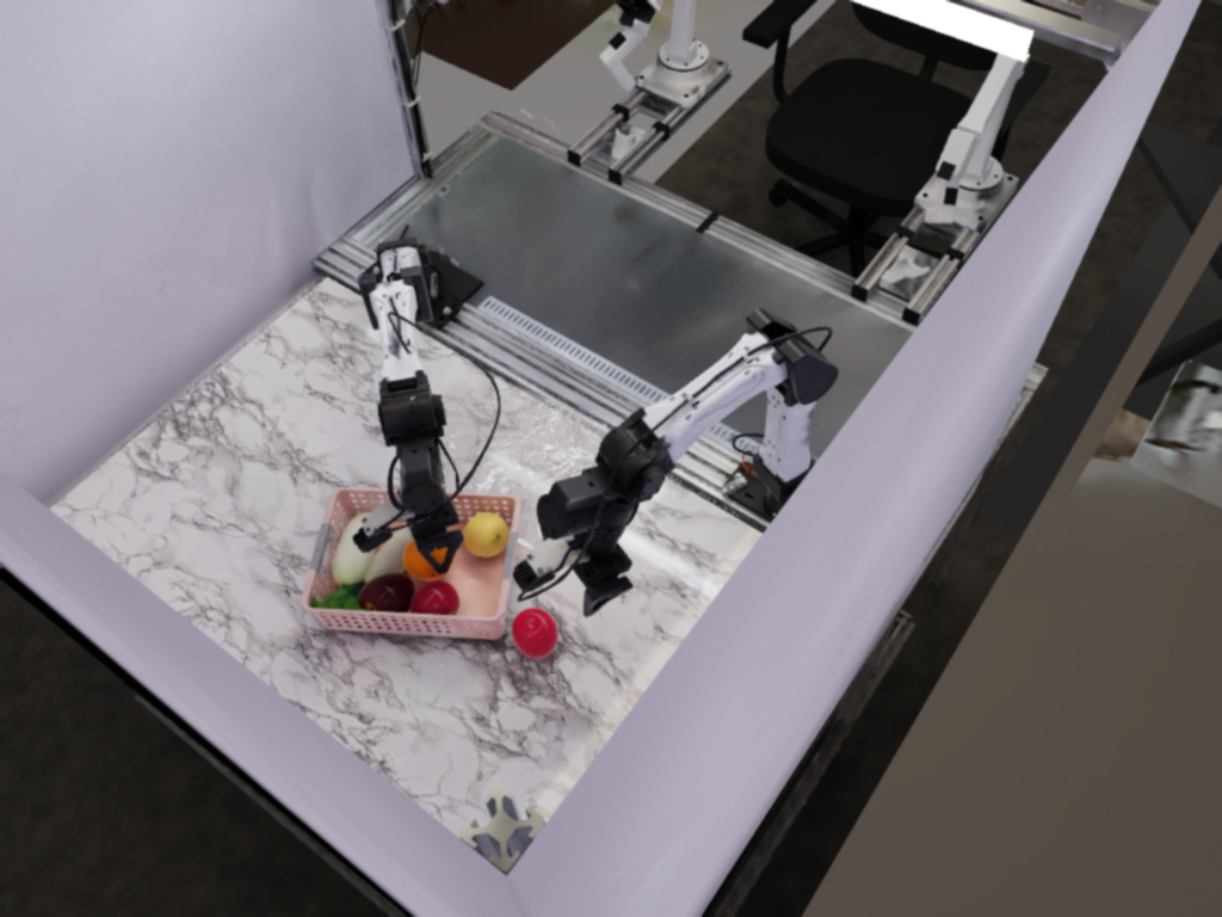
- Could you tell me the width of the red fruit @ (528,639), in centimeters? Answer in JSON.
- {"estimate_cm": 7}
